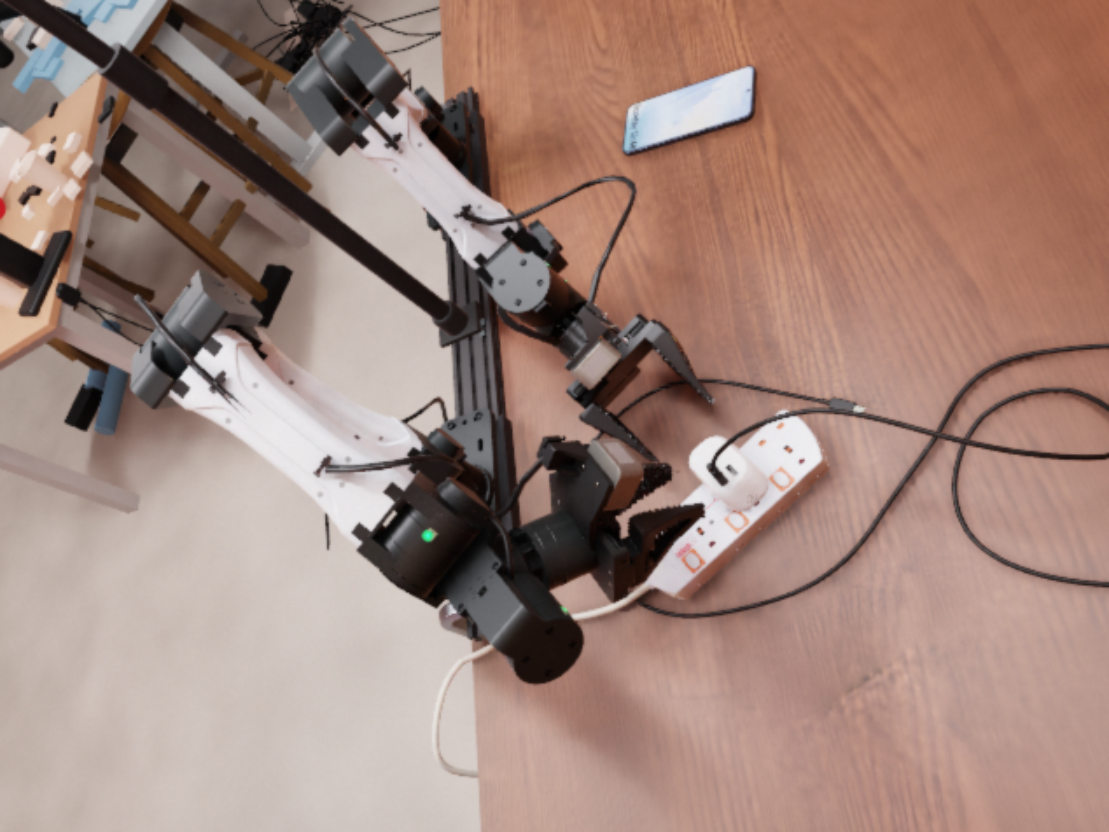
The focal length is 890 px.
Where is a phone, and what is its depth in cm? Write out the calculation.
Pixel: (725, 110)
Edge pixels: (624, 134), (755, 91)
Size in pixels = sqrt((755 - 624)**2 + (134 - 91)**2) = 138 px
Actual size ~ 15.7 cm
Distance from the camera = focal length * actual size / size in pixels = 890 * 15.7 / 138 = 101.3 cm
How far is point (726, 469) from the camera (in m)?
0.788
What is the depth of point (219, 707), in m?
2.278
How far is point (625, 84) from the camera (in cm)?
112.9
